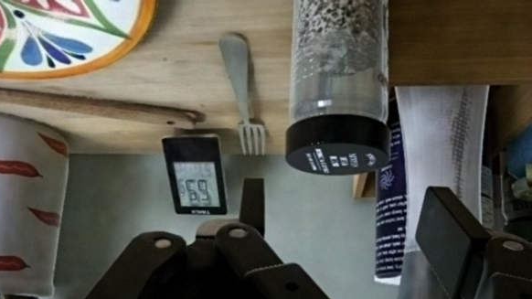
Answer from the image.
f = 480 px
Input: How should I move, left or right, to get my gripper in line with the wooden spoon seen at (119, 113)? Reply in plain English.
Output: Pretty sure it's left.
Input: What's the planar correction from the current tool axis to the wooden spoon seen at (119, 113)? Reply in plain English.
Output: To center the wooden spoon seen at (119, 113) on the tool axis, the gripper moves 6 inches left and 2 inches down.
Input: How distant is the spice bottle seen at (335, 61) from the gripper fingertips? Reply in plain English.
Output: Estimated at 3 inches.
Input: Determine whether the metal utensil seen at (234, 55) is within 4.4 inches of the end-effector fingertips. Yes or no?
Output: no
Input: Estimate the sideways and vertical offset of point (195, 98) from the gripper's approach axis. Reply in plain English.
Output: The in-plane displacement from the gripper axis to point (195, 98) amounts to 3 inches left and 1 inch down.
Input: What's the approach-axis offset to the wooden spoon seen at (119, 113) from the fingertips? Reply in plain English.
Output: 11 inches ahead.
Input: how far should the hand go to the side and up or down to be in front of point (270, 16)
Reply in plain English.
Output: 1 inch left and 2 inches up, then it's aligned.
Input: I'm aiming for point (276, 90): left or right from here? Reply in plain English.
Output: My answer: left.
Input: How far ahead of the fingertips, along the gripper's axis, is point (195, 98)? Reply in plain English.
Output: 10 inches ahead.
